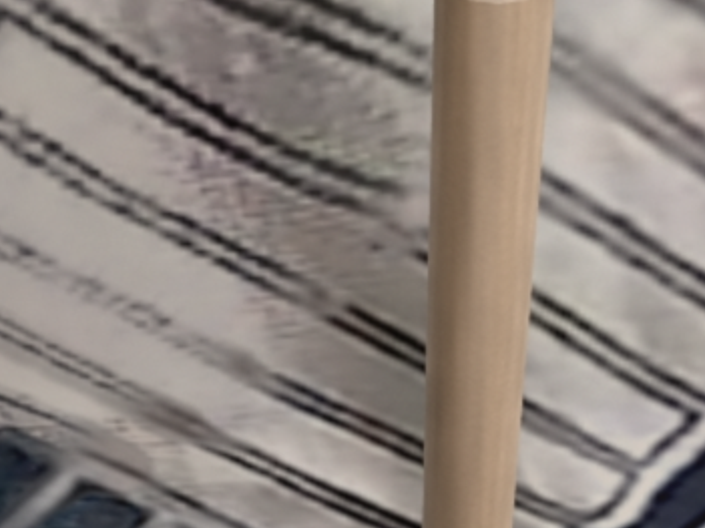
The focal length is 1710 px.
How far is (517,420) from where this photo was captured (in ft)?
0.29

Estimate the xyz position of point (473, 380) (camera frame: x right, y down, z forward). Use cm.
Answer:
(0.6, 0.6, 8.6)

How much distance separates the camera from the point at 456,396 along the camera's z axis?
0.285 feet

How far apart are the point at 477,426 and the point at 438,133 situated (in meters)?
0.02

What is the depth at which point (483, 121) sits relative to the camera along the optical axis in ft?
0.24

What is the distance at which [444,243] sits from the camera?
8.1cm

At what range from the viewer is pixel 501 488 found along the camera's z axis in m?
0.09

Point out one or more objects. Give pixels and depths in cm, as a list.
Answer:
- beige chopstick (485, 87): 7.3 cm

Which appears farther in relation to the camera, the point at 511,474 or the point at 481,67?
the point at 511,474

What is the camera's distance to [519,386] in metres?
0.09

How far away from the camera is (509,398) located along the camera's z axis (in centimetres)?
8.8

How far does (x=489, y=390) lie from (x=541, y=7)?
0.02m

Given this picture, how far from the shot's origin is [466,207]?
7.8 centimetres

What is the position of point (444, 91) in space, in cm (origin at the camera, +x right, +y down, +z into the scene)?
(0.4, -0.8, 7.5)

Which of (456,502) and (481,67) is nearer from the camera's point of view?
(481,67)
